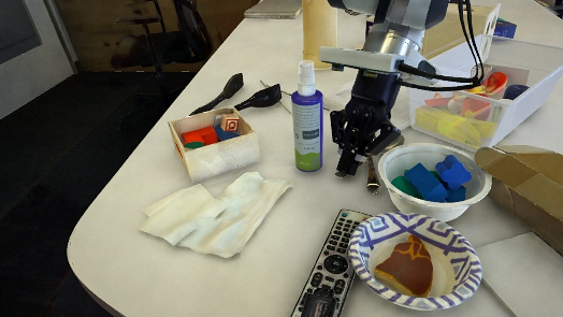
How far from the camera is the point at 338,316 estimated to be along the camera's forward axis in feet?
1.286

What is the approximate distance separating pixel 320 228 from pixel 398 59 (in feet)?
0.847

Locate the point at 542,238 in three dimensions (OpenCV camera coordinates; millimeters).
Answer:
(354, 108, 492)

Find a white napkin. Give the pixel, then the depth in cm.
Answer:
[230,231], 52.8 cm

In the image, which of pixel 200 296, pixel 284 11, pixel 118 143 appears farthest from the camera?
pixel 118 143

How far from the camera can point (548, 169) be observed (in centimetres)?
50.1

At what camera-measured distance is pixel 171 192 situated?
2.061 ft

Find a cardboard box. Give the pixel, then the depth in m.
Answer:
(518, 178), 0.488 m

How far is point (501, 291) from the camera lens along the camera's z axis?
0.421m

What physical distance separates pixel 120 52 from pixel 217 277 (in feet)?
6.756

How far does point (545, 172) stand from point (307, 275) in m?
0.346

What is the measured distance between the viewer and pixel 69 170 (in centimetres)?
205.7

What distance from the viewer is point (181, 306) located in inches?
17.39

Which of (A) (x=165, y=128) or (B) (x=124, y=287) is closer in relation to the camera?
(B) (x=124, y=287)

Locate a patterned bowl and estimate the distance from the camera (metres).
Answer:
(436,235), 0.478 metres

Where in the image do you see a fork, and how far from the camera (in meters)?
(372, 185), 0.598 meters

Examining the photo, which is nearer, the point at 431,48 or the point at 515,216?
the point at 515,216

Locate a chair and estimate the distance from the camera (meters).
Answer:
(155, 44), 2.261 meters

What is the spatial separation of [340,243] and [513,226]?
253 mm

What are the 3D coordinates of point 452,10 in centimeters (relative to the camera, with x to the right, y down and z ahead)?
(45.2, -39.0, 98.0)

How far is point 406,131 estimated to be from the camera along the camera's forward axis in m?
0.743

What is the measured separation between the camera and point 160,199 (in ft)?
2.020
